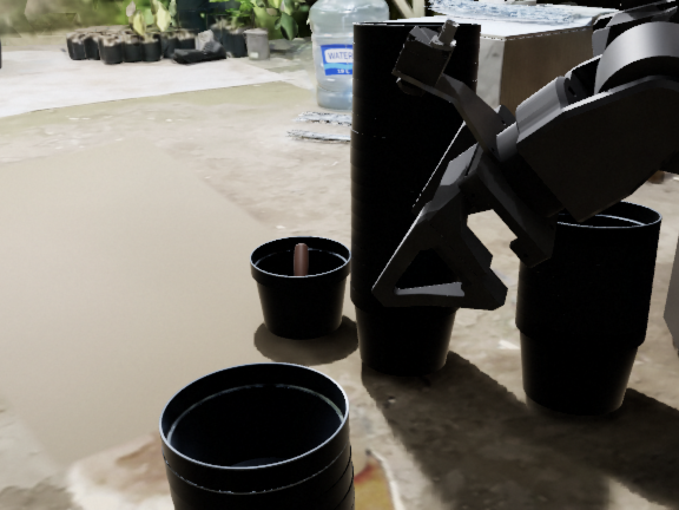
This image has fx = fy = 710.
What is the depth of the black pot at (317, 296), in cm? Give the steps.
True span ~ 12.2 cm
Edge pixels: (257, 288), (345, 288)
Span in the image = 345 - 257 = 88 px
Depth = focal length * true span / span in the image = 710 * 12.2 / 88 = 98.4 cm
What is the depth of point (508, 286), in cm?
112.0
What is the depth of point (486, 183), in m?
0.375
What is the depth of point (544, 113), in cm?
37.4
